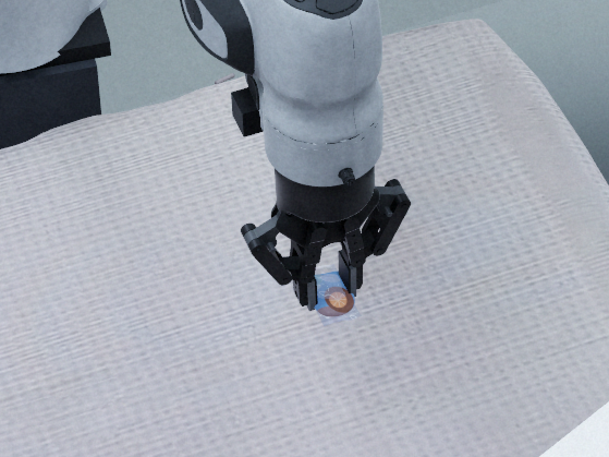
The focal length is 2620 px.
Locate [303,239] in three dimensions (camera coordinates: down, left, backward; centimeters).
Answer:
(0.8, 0.1, -199.1)

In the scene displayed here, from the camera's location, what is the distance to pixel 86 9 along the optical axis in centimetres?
237.9

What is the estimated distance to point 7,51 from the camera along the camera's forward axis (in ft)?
7.65

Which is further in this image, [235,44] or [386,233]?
[386,233]

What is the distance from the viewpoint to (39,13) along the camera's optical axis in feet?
7.62

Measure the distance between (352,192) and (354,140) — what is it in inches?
2.48

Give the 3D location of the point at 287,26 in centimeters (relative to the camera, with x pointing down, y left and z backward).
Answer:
(-13.9, 1.2, -180.4)

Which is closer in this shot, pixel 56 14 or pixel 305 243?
pixel 305 243

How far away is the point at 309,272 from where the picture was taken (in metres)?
2.02

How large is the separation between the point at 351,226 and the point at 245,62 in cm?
18.1

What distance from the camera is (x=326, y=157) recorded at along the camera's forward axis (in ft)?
6.19

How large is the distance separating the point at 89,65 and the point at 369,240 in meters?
0.44

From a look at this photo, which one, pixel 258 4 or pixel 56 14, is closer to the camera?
pixel 258 4

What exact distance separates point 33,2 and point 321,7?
576 mm

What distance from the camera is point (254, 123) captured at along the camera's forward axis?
1.98 m

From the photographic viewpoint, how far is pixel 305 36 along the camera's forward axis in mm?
1802

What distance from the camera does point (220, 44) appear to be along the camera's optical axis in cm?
187.7

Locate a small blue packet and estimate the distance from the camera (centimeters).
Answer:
(327, 308), 205.0 centimeters
